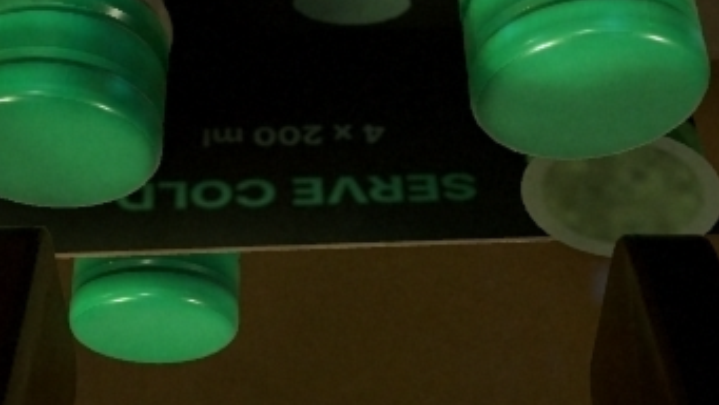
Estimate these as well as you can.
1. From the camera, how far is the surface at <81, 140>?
13 centimetres from the camera.
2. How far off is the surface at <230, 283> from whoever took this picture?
Depth: 18 centimetres.
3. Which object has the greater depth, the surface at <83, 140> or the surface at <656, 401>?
I'd go with the surface at <83, 140>.
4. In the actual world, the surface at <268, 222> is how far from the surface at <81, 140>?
Just about 4 centimetres.
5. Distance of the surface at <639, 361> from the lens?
Somewhere near 9 centimetres.
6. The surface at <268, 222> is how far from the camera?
About 16 centimetres.
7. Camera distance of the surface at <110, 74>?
The camera is 13 centimetres from the surface at <110, 74>.
